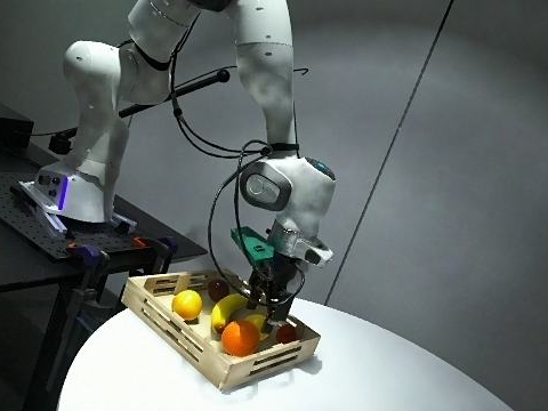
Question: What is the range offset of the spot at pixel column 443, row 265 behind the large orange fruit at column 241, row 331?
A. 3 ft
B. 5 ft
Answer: A. 3 ft

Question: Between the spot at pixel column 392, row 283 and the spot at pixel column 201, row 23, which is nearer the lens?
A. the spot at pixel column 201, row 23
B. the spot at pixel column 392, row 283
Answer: B. the spot at pixel column 392, row 283

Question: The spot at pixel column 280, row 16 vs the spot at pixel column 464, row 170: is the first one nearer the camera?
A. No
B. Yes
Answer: B. Yes

